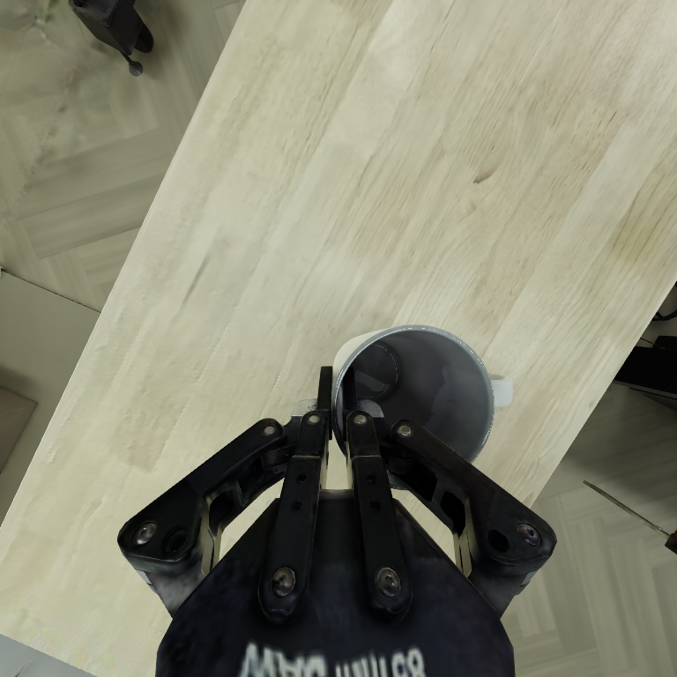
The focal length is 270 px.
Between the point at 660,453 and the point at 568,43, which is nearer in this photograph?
the point at 568,43

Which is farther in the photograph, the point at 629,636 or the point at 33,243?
the point at 629,636

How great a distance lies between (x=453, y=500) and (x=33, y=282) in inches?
55.88

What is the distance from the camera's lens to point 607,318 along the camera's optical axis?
0.286 meters

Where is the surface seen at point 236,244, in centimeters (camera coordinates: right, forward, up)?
(-10.3, 27.4, 9.5)

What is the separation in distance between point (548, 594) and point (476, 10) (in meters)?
1.739

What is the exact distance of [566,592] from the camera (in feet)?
3.577

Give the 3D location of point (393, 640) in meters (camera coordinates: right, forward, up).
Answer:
(0.013, 0.061, -0.069)

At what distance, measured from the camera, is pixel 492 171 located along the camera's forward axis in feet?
0.886

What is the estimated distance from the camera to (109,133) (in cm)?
90.3

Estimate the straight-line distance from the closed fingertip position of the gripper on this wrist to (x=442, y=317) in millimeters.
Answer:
170

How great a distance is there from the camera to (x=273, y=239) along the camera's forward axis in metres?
0.274

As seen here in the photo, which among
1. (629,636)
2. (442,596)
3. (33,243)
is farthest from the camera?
(629,636)

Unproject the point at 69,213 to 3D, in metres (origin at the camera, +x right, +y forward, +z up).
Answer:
(-0.923, 0.925, 0.428)

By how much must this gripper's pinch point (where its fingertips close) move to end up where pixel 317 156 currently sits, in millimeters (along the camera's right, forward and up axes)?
(-20, 104, 205)

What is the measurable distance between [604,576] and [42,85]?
2.724 m

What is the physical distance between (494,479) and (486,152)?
345 mm

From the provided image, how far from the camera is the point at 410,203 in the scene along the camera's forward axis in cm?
27.2

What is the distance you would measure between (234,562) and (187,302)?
0.854 ft

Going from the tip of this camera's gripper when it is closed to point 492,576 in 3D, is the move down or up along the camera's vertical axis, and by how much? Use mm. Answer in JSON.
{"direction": "down", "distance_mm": 43}

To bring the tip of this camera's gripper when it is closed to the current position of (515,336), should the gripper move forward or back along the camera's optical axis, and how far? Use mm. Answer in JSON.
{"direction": "forward", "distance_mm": 124}

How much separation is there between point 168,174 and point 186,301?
124 mm

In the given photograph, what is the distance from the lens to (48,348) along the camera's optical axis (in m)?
0.956

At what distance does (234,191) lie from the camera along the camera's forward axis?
269 mm

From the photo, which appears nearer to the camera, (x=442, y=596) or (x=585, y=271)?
(x=442, y=596)

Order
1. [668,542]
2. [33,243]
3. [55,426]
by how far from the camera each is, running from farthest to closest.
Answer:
1. [33,243]
2. [668,542]
3. [55,426]

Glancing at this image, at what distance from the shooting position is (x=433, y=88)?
0.860 ft
